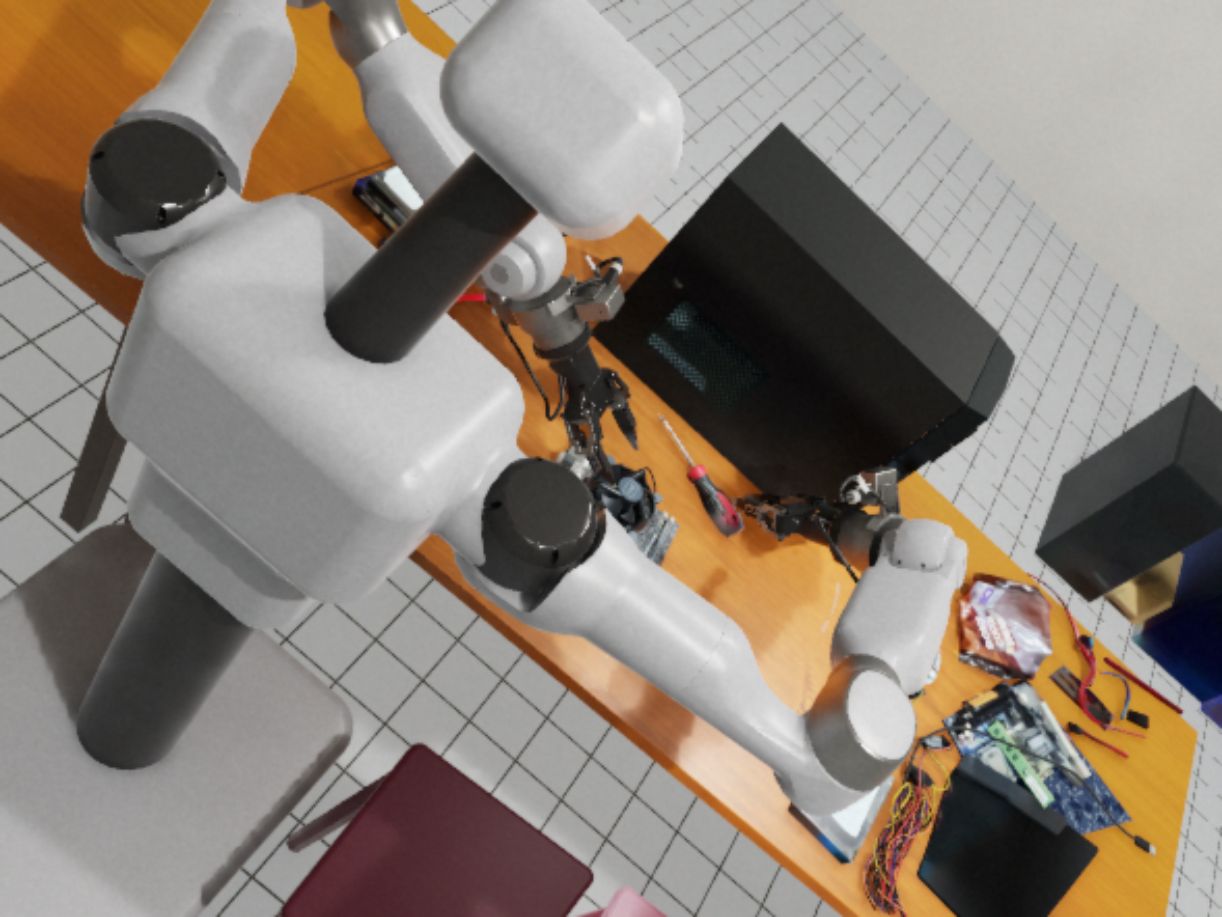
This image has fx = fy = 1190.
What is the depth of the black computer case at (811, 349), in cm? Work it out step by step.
Real span ≈ 44.0 cm
Edge pixels: (684, 226), (928, 462)
Span in the image = √((928 - 684)² + (462 - 226)²) = 339 px
Depth = focal length · real span / span in the image = 1190 · 44.0 / 339 = 154.5 cm
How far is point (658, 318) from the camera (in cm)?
160.4
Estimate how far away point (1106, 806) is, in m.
1.779
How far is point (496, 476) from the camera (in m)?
0.981
